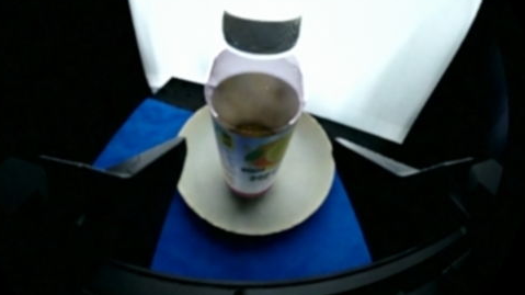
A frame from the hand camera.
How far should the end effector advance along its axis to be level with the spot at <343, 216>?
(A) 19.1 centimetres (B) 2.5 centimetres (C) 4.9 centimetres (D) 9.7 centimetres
C

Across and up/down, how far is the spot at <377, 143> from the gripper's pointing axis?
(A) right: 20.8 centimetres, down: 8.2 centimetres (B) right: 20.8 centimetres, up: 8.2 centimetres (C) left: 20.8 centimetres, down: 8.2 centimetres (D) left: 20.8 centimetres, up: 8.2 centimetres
A

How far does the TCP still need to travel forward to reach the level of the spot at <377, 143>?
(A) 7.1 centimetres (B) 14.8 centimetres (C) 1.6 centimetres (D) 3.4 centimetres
B

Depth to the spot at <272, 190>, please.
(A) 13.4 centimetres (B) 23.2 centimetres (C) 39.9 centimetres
B

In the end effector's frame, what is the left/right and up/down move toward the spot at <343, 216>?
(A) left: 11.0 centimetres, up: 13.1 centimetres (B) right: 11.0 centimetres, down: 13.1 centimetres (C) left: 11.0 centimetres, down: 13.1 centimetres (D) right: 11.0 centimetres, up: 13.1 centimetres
B

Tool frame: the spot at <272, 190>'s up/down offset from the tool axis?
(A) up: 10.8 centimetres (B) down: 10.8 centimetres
B

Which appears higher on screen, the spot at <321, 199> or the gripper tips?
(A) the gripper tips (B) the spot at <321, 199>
A

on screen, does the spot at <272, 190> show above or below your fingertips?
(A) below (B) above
A

